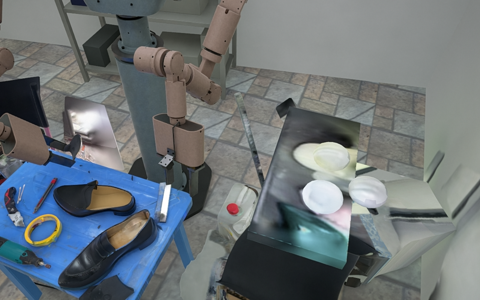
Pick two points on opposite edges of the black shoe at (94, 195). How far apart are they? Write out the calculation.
Actual span ≈ 10.8 cm
Edge pixels: (94, 180), (95, 214)
Span in the image = √((95 - 94)² + (214 - 180)²) = 34 px
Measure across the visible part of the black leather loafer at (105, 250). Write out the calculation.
Actual span ≈ 9.7 cm
Edge pixels: (96, 237), (115, 264)
Span in the image = √((115 - 96)² + (264 - 237)²) = 33 px
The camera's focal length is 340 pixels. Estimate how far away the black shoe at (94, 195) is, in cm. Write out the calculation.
Distance from the camera = focal length · actual span / span in the image = 340 · 10.8 / 34 = 108.0 cm
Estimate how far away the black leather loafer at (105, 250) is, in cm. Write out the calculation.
Distance from the camera = focal length · actual span / span in the image = 340 · 9.7 / 33 = 99.9 cm
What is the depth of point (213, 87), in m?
1.010
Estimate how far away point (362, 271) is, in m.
1.273
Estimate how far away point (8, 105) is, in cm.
143.5
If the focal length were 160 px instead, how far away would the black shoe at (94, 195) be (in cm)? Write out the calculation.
Distance from the camera = focal length · actual span / span in the image = 160 · 10.8 / 34 = 50.8 cm
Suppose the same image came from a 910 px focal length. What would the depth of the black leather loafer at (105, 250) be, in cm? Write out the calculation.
Distance from the camera = focal length · actual span / span in the image = 910 · 9.7 / 33 = 267.5 cm
